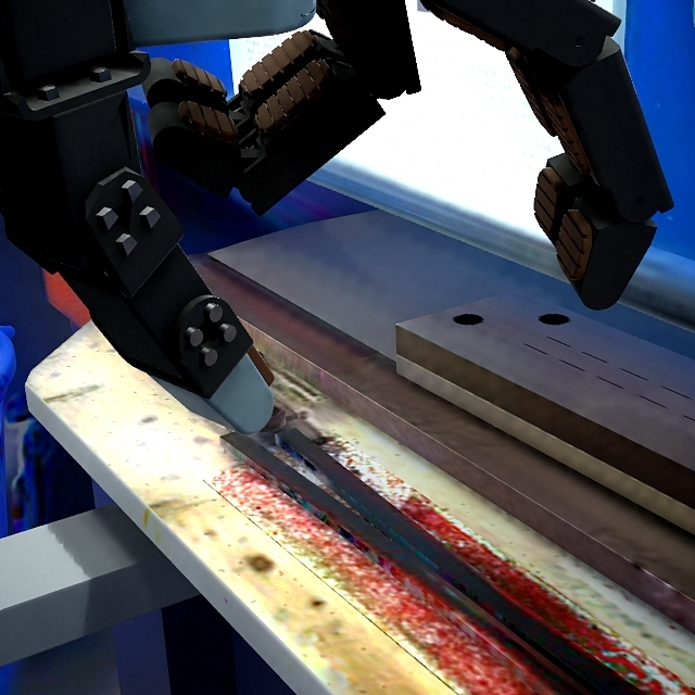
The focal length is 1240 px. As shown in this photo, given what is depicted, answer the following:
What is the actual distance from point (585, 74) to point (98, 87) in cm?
11.7

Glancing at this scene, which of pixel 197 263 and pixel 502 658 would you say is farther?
pixel 197 263

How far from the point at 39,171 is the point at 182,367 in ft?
0.184

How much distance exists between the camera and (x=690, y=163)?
39.4 centimetres

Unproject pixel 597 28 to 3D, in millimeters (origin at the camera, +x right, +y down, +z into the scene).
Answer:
(57, -73, 284)

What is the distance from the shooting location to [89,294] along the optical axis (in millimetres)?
268

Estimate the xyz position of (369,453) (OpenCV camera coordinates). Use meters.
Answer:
(0.010, 0.049, 0.573)

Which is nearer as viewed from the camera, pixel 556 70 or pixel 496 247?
pixel 556 70

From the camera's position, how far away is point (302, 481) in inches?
21.15

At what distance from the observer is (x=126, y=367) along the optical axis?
0.678 m

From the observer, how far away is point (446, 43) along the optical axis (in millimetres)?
478

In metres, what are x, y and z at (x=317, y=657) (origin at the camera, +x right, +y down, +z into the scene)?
(-0.010, 0.108, 0.432)

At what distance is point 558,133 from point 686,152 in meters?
0.101

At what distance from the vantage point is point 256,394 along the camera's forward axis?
0.970 ft

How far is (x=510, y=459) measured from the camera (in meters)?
0.526

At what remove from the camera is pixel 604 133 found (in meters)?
0.298

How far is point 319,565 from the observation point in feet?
1.589

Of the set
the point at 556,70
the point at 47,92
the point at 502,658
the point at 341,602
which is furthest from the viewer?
the point at 341,602

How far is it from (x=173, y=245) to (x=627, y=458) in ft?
0.905

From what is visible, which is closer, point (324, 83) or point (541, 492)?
point (324, 83)

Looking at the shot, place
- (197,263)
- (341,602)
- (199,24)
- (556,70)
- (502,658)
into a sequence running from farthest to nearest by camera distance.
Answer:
(197,263) > (341,602) > (502,658) > (556,70) > (199,24)

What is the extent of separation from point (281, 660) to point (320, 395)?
0.210 metres
